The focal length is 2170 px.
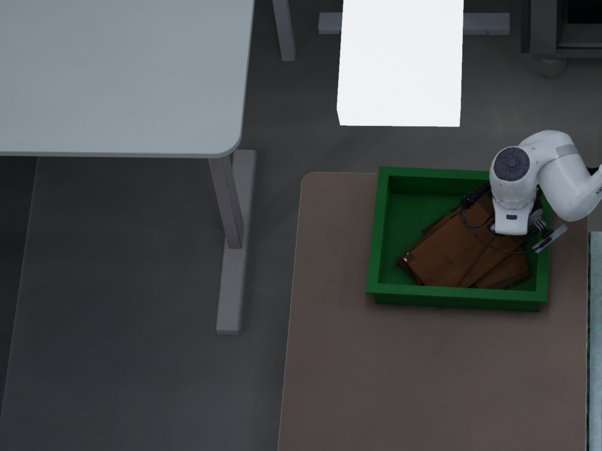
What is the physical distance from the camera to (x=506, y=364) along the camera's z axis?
437.9 cm

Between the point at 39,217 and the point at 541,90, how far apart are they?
4.489 feet

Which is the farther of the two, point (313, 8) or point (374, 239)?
point (313, 8)

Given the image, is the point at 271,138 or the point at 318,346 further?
the point at 271,138

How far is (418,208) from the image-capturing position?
4578 millimetres

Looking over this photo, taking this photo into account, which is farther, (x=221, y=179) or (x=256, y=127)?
(x=256, y=127)

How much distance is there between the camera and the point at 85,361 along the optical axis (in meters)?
5.469

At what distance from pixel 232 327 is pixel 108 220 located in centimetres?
48.7

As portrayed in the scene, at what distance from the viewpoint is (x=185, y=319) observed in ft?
18.063

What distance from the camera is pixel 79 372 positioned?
214.77 inches

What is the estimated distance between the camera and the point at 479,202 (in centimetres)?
452.3

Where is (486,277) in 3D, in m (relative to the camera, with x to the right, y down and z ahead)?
(0.382, 0.108, 4.474)

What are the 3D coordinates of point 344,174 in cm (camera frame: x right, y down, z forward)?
(9.2, -10.9, 464.3)

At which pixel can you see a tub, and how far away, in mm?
(420, 205), 4582 mm

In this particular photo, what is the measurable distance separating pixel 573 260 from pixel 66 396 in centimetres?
152.3

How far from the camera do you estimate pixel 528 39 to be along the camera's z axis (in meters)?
5.778

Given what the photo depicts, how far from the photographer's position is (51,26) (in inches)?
193.41

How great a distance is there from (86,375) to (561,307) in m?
1.488
